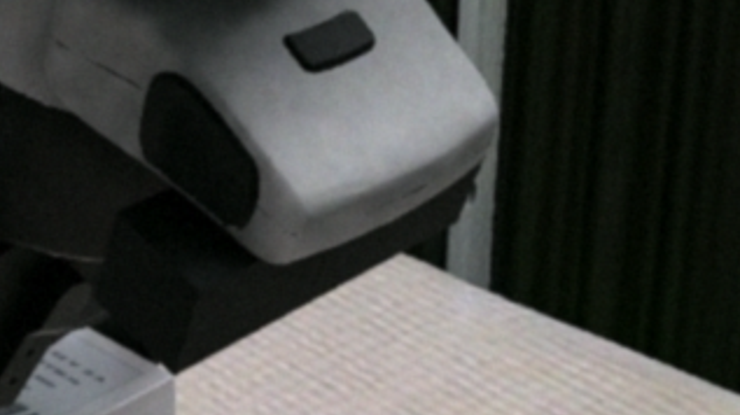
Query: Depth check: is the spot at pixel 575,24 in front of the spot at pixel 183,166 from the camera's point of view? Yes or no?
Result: No
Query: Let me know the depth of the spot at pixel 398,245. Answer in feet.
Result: ~1.3 ft
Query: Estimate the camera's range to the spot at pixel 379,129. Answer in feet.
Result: ~1.2 ft
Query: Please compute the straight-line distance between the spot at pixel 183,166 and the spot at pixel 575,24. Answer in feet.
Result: ~3.8 ft
